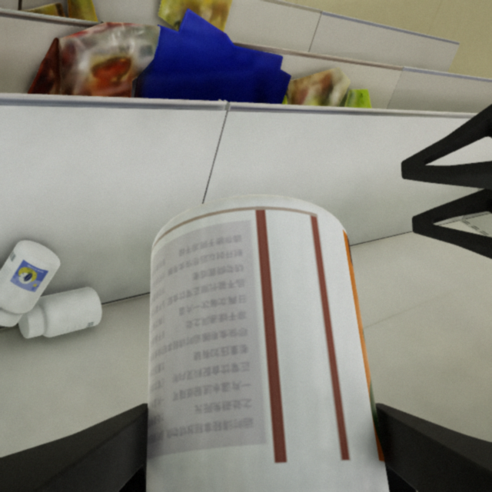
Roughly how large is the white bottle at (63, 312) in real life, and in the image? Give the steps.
Actual size ≈ 6.9 cm
Endpoints: (43, 317), (101, 304)
Size in the image = √((101 − 43)² + (317 − 304)²) = 59 px
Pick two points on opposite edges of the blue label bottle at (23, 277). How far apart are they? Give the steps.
Actual size ≈ 8.0 cm
Endpoints: (3, 309), (44, 246)
Size in the image = √((44 − 3)² + (309 − 246)²) = 75 px
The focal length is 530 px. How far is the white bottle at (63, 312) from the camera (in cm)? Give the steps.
Depth = focal length × actual size ÷ size in the image = 530 × 6.9 ÷ 59 = 62.0 cm
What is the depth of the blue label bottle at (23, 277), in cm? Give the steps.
Depth = focal length × actual size ÷ size in the image = 530 × 8.0 ÷ 75 = 56.5 cm
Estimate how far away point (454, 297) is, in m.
1.013
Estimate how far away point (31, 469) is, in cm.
6.4
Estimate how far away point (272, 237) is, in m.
0.104
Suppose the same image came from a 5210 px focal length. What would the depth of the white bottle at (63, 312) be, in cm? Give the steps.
Depth = focal length × actual size ÷ size in the image = 5210 × 6.9 ÷ 59 = 609.3 cm
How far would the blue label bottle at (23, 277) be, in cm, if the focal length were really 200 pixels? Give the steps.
Depth = focal length × actual size ÷ size in the image = 200 × 8.0 ÷ 75 = 21.3 cm
